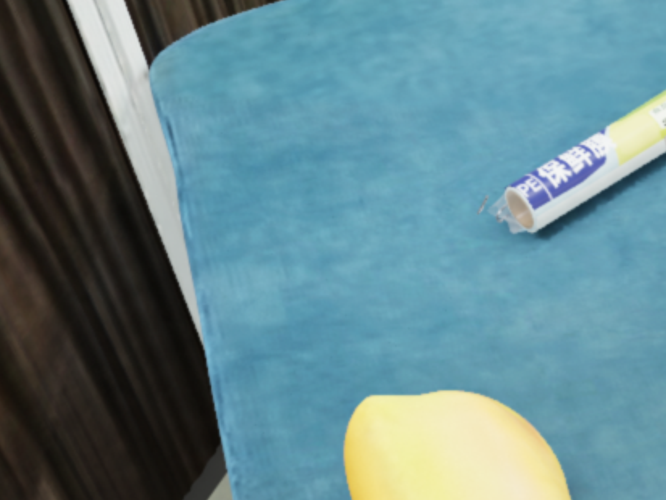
Estimate the distance from the camera to pixel column 626, row 281. The distance between the camera and pixel column 626, row 281 comes out to 88.9cm.
Can you tell me whether pixel column 452, row 12 or pixel column 171, row 444 is closer to the camera? Between pixel column 452, row 12 and pixel column 171, row 444, the one that comes first in depth is pixel column 452, row 12.
Looking at this photo, what's the depth of pixel column 545, row 71? Pixel column 545, row 71 has a depth from the camera of 106.3cm.
In this picture, how far from the camera is pixel column 147, row 83? Seen from the camera, pixel column 147, row 83 lies at a depth of 122.0cm.
distance camera pixel column 86, row 26 Looking through the camera, pixel column 86, row 26 is about 114.4cm away.
If you stretched a string from pixel column 147, row 83 straight to pixel column 171, row 444, how long would it be? Going straight from pixel column 147, row 83 to pixel column 171, row 444 covers 35.7cm.
